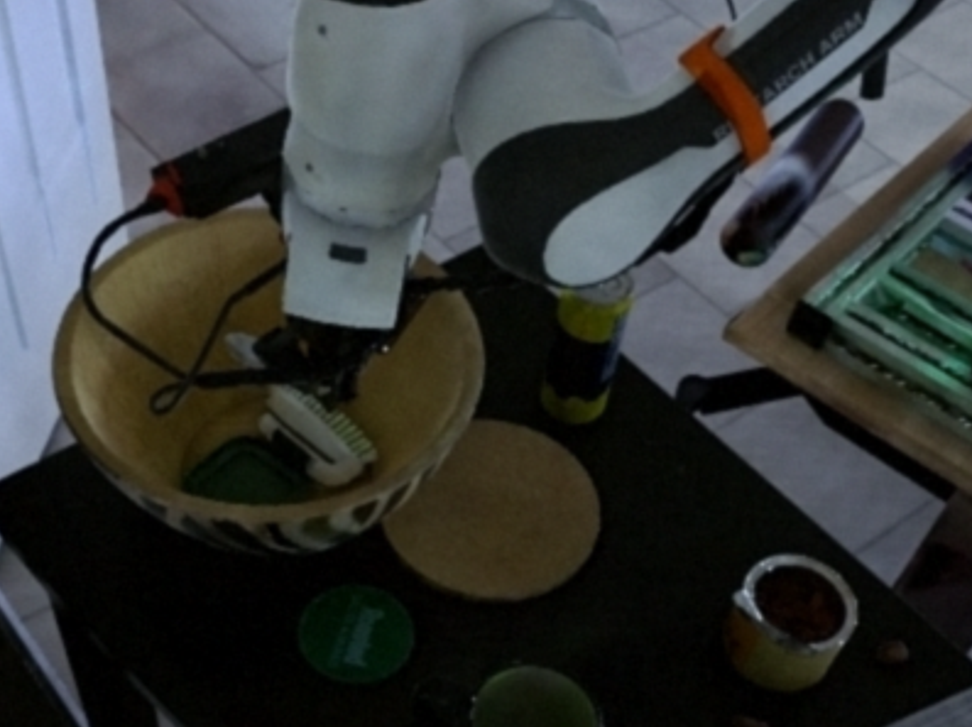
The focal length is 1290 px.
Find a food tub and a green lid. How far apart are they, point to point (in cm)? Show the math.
Food tub: pixel (794, 662), depth ≈ 94.6 cm
Green lid: pixel (341, 640), depth ≈ 97.5 cm
Difference across the image ≈ 33.4 cm
Depth difference = 97.5 - 94.6 = 2.9 cm
Distance = √(difference across the image² + depth difference²) = √(33.4² + 2.9²) = 33.5 cm
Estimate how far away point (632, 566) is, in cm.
104.0
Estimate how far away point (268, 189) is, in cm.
76.4
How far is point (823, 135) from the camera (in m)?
1.398
